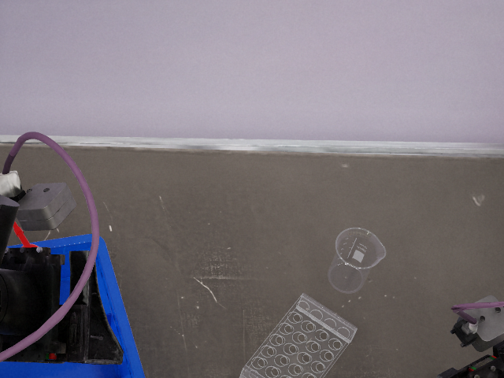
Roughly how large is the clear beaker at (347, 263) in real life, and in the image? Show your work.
Real size ≈ 8.2 cm
Edges: (331, 285), (371, 232)
Apparent size = √((371 − 331)² + (285 − 232)²) = 66 px
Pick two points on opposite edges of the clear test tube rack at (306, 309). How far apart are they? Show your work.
Real size ≈ 8.1 cm
Edges: (272, 331), (325, 374)
Apparent size = √((325 − 272)² + (374 − 331)²) = 68 px
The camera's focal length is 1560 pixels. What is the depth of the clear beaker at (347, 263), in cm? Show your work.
Depth = focal length × real size / apparent size = 1560 × 8.2 / 66 = 193.8 cm
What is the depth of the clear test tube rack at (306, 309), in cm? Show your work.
Depth = focal length × real size / apparent size = 1560 × 8.1 / 68 = 185.8 cm
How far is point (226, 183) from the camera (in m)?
1.915
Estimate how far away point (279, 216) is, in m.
1.902
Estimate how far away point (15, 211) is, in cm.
130.4
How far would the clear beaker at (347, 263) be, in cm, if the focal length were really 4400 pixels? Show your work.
Depth = focal length × real size / apparent size = 4400 × 8.2 / 66 = 546.7 cm
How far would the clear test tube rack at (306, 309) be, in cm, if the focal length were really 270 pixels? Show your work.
Depth = focal length × real size / apparent size = 270 × 8.1 / 68 = 32.2 cm
